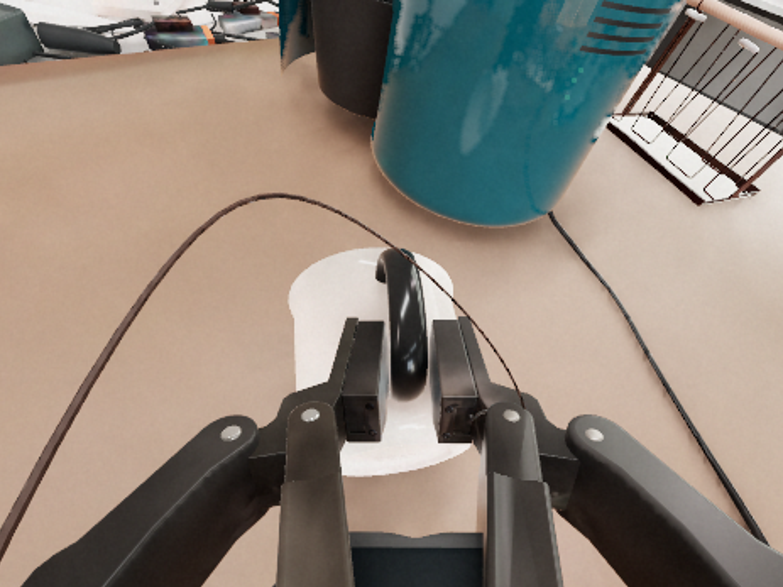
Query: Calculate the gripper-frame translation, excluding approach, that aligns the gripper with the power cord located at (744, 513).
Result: 9.4 in right, 6.6 in down.
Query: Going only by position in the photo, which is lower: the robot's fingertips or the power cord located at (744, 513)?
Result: The power cord located at (744, 513).
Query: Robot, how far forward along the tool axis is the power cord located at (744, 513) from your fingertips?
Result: 1.4 in.
